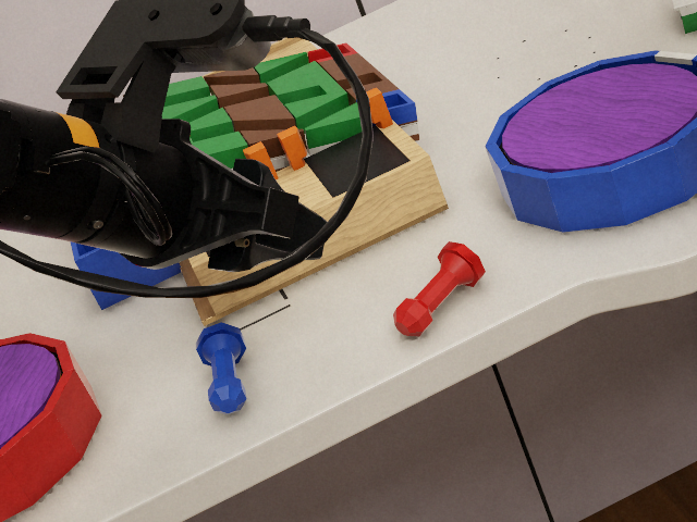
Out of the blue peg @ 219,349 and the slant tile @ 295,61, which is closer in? blue peg
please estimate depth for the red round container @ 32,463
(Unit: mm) 694
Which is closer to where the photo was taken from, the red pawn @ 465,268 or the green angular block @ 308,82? red pawn
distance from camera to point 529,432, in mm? 1494
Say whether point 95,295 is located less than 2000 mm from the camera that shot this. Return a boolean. true
